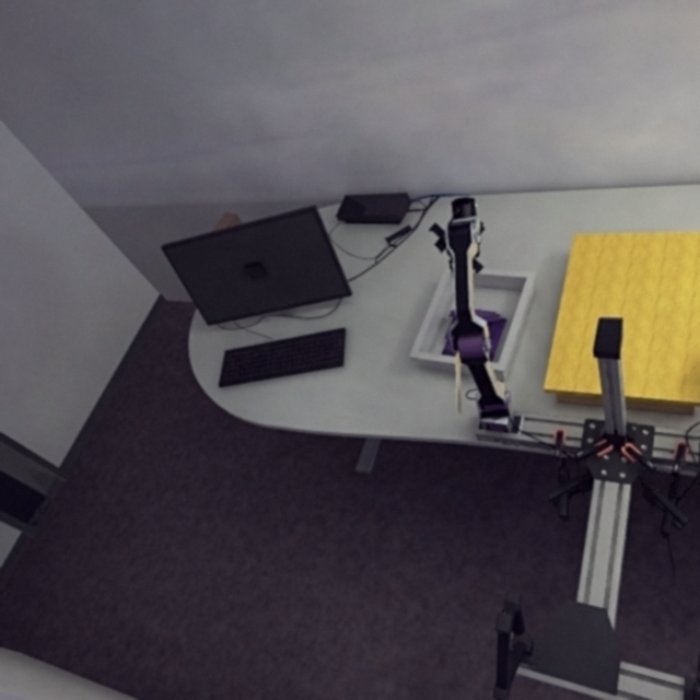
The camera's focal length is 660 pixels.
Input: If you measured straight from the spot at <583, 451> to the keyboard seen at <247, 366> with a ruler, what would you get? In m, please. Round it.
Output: approximately 1.1 m
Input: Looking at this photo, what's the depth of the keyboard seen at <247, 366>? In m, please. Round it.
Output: approximately 2.2 m
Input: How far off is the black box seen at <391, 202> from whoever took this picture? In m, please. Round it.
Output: approximately 2.4 m
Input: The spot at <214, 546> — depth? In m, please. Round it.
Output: approximately 2.7 m
